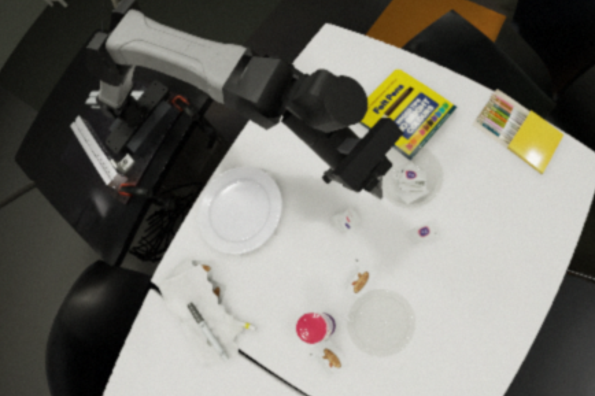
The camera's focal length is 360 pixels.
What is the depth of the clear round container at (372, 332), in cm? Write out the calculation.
Actual size ≈ 12.5 cm
Edge pixels: (381, 289), (381, 357)
Size in pixels = 357 − 289 = 68 px
Depth = focal length × actual size / size in pixels = 360 × 12.5 / 68 = 66.2 cm
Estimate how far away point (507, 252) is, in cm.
64.2
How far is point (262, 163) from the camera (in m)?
0.74
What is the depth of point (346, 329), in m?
0.66
